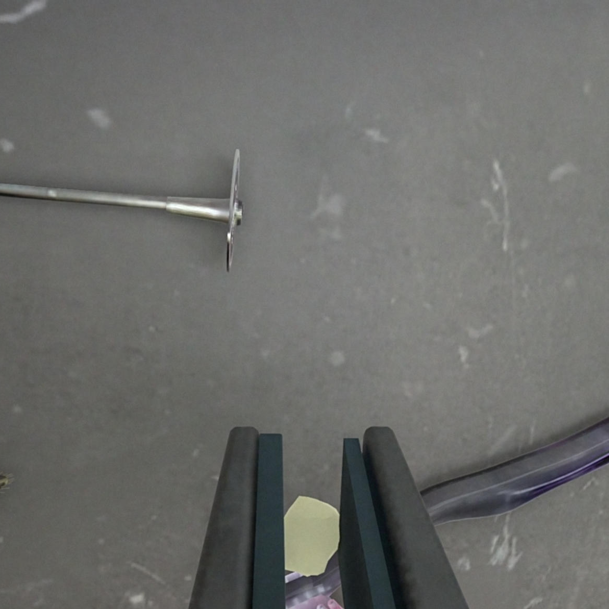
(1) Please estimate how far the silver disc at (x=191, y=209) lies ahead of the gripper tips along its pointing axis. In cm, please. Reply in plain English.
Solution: Along where the gripper points, the separation between its tips and the silver disc at (x=191, y=209) is 3.9 cm.
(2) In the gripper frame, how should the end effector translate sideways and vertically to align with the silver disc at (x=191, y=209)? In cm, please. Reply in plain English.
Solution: To line the gripper up with the silver disc at (x=191, y=209) in its own frame, it should move 2.0 cm to the left and 3.1 cm up.
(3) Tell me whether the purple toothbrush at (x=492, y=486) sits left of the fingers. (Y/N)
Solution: N
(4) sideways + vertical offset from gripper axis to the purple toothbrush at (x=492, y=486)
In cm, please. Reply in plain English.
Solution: The sideways and vertical offset from the gripper's axis to the purple toothbrush at (x=492, y=486) is 4.5 cm to the right and 3.5 cm down.
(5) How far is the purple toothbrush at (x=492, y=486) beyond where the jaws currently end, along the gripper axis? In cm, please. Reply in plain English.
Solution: Only counting the approach direction, the purple toothbrush at (x=492, y=486) is forward of the fingertip plane by 4.6 cm.
